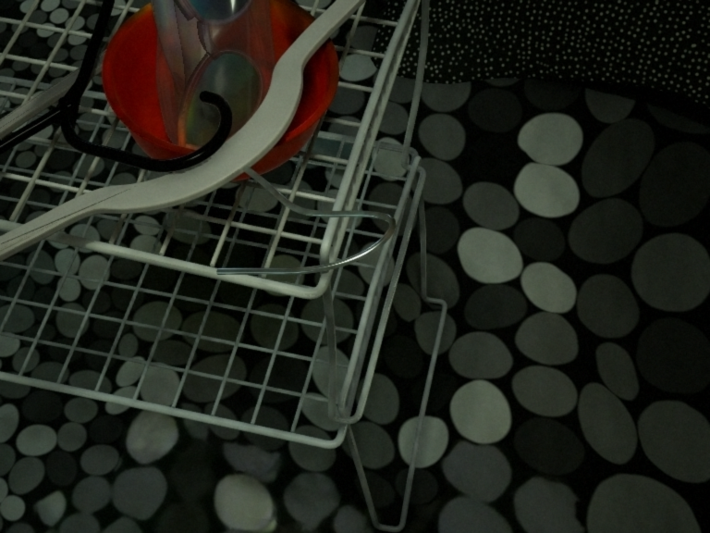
how much farther is the white wire rack near (81, 392) compared to the wire shelf near (335, 240)
~0.165 meters
how much farther is pixel (650, 499) compared to the black hanger near (67, 107)
~0.281 meters
how much farther is pixel (557, 140) compared to pixel (273, 485)
~0.171 meters
how much farther is pixel (640, 104) compared to the white plastic hanger near (181, 183)
~0.485 meters
Pixel (508, 302): less than 2 meters from camera? Reply YES or NO.
YES
Can you measure the wire shelf near (335, 240) to the black hanger near (67, 107)?
~0.154 meters
Depth estimate for pixel (671, 290), please.
~0.952 meters
